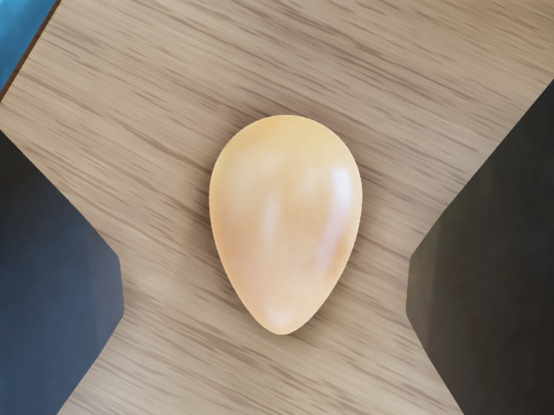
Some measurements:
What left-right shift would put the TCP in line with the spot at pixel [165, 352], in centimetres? left: 2.4 cm
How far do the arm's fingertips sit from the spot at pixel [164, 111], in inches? 2.1 in
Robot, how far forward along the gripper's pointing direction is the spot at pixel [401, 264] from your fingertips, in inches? 1.0 in
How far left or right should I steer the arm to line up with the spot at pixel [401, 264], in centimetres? right: 3.2 cm
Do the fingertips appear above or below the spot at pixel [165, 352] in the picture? above
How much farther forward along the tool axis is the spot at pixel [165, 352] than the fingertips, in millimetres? 16 mm
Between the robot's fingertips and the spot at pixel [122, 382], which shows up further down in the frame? the spot at pixel [122, 382]
